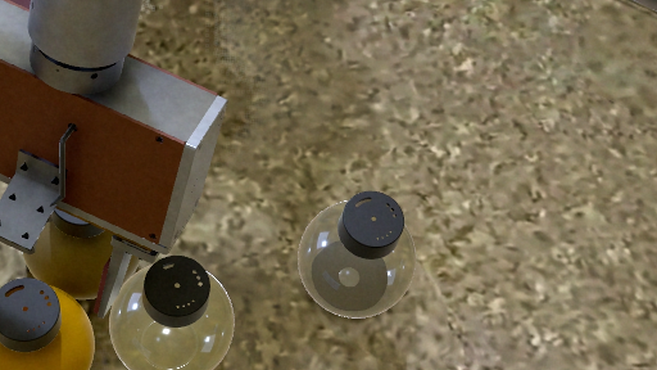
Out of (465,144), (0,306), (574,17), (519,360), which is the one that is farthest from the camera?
(574,17)

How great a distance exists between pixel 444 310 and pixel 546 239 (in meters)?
0.10

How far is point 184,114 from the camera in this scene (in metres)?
0.68

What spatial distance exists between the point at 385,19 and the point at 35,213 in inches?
17.26

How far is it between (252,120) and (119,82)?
33.3 centimetres

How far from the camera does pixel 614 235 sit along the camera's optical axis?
1.02m

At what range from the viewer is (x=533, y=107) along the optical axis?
1058 mm

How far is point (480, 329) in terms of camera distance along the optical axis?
38.00 inches

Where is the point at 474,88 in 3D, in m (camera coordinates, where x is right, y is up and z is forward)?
(0.114, 0.076, 1.057)

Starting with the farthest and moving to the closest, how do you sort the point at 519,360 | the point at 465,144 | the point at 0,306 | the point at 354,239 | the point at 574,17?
the point at 574,17 → the point at 465,144 → the point at 519,360 → the point at 354,239 → the point at 0,306

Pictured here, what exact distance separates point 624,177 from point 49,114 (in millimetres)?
513

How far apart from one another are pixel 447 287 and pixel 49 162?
1.198 feet

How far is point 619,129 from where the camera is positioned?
3.480 ft

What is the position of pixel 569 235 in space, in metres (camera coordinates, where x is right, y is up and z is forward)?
(0.180, -0.038, 1.011)

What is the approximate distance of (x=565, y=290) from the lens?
989 millimetres

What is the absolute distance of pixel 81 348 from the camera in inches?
33.64

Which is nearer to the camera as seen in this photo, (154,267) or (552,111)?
(154,267)

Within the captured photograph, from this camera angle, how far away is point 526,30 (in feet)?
3.58

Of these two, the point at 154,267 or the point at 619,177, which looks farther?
the point at 619,177

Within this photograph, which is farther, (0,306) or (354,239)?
(354,239)

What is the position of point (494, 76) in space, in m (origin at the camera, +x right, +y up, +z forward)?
(0.131, 0.085, 1.065)

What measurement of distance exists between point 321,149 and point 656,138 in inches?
10.56

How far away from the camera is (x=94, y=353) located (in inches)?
36.00
